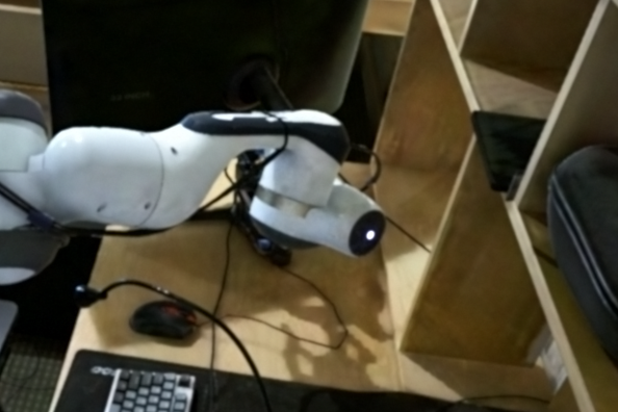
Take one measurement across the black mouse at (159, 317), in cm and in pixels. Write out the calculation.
True size ≈ 11.5 cm
Edge pixels: (132, 314), (195, 322)
Size in pixels = sqrt((195 - 132)^2 + (322 - 314)^2) = 64 px
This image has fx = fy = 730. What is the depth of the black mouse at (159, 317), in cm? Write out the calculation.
Depth = focal length * true size / size in pixels = 730 * 11.5 / 64 = 131.2 cm
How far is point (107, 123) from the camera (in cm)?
132.1
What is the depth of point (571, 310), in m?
0.71
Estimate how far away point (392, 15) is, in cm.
218.1
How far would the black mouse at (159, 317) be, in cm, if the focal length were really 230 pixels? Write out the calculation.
Depth = focal length * true size / size in pixels = 230 * 11.5 / 64 = 41.3 cm
